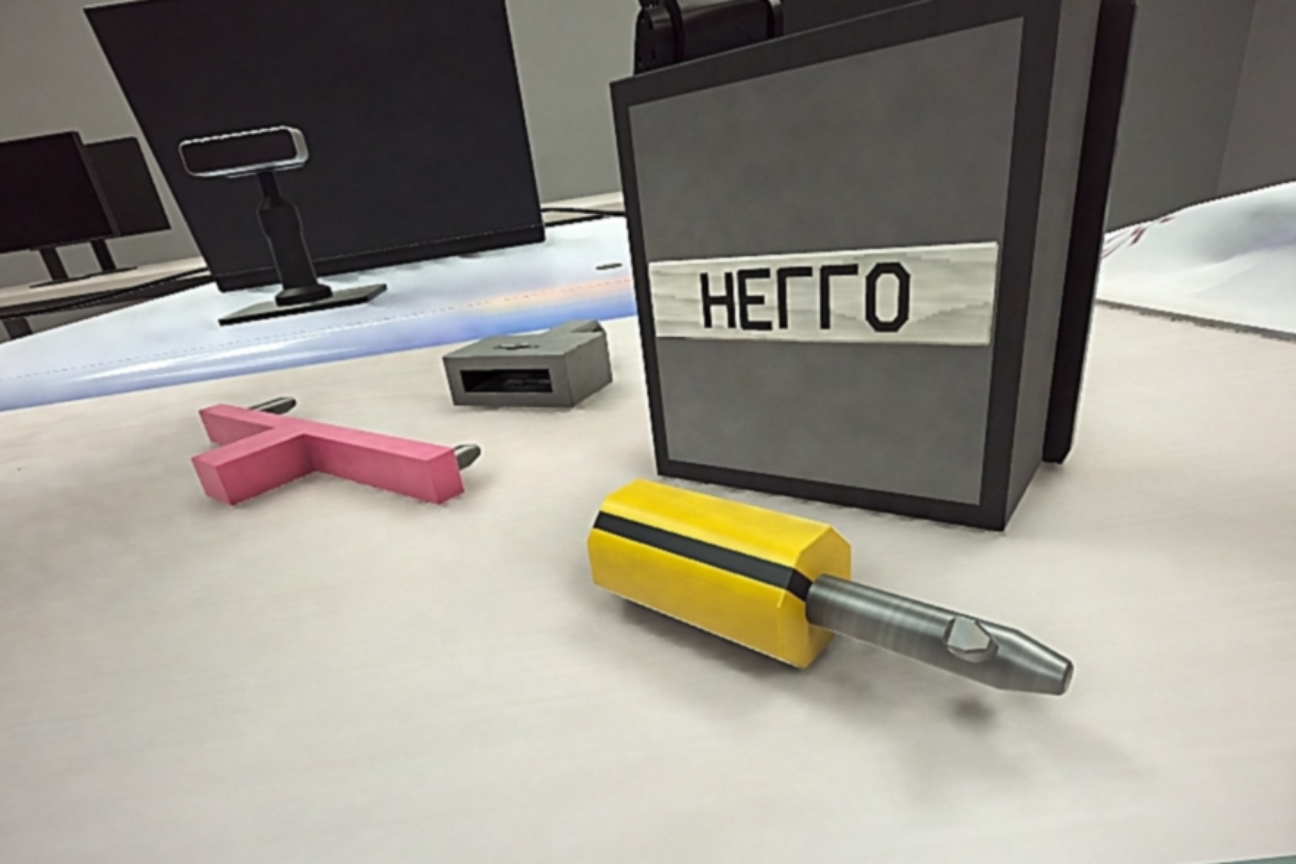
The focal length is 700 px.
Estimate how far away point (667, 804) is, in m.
0.068
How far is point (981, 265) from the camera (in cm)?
9.0
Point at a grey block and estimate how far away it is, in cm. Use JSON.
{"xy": [564, 358], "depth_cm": 18.5}
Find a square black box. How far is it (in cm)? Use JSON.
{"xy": [842, 289], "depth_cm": 10.2}
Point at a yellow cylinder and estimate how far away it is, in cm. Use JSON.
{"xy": [721, 560], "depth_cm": 8.1}
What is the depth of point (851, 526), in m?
0.112
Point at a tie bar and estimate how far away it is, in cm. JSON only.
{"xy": [273, 463], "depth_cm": 16.4}
